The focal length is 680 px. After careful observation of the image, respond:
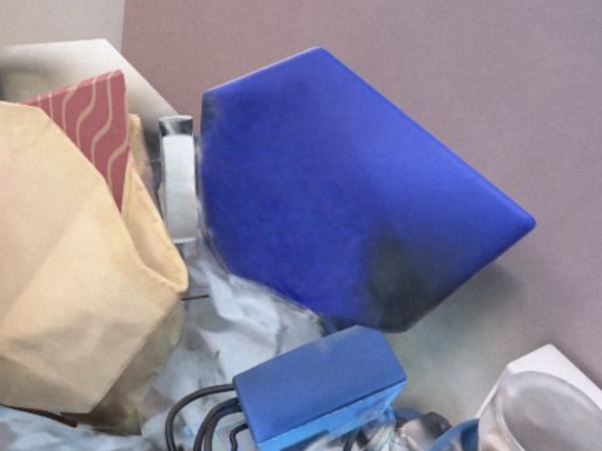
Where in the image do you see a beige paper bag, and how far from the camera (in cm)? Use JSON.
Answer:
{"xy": [52, 224], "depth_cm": 46.7}

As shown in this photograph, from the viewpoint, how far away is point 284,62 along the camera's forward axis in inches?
20.29

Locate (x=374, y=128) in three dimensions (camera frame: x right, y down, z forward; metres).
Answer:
(0.050, -0.066, 0.465)

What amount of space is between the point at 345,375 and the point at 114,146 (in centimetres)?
22.3

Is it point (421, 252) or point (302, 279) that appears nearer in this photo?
point (421, 252)

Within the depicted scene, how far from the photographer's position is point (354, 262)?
0.50 metres

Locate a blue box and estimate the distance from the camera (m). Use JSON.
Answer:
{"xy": [333, 399], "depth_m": 0.448}

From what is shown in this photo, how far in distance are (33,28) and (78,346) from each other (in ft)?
3.28

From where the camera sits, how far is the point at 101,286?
1.455 feet

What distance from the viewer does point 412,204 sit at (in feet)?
1.47

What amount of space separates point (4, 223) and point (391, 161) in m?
0.29

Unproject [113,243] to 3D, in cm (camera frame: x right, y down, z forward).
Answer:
(-11.9, 1.1, 43.3)

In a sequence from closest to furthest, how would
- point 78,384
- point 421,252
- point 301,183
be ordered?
1. point 421,252
2. point 301,183
3. point 78,384

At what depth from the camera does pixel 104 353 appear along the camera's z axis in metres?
0.48

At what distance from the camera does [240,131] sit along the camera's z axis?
20.68 inches

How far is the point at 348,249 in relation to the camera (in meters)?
0.49

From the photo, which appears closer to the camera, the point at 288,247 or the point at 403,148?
the point at 403,148

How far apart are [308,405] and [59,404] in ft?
0.77

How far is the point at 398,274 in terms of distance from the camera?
0.48 meters
